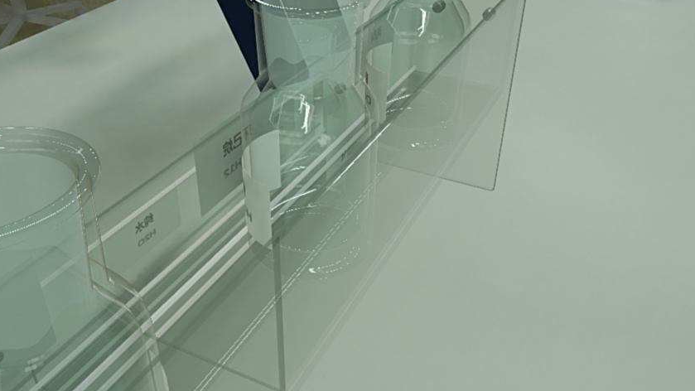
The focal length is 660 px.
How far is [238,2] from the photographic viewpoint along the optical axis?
28.2 centimetres

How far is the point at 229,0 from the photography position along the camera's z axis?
0.283 m

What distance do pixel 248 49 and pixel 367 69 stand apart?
54mm

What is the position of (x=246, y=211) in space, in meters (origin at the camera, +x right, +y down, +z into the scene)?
(-0.034, 0.005, 0.218)

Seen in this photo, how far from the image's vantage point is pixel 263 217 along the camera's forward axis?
0.681 ft

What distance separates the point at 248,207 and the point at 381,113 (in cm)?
9.4

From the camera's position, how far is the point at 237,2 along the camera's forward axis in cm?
28.2

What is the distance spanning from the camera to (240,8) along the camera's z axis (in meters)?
0.283

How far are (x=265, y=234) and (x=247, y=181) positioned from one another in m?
0.018

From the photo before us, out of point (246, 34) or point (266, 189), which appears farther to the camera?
point (246, 34)

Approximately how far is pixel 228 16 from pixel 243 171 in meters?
0.108

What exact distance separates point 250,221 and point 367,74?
103 mm

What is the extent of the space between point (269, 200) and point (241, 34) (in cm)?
11.6

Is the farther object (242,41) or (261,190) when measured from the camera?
(242,41)

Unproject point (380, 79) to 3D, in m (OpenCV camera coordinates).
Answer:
(0.014, -0.049, 0.278)

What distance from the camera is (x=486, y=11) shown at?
334 mm

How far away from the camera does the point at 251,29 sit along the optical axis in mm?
286

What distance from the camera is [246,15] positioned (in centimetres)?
28.3

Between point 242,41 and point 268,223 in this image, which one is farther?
point 242,41

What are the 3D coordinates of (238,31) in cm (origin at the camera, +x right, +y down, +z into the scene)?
(-4.8, -7.2, 29.0)

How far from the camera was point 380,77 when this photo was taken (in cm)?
27.8
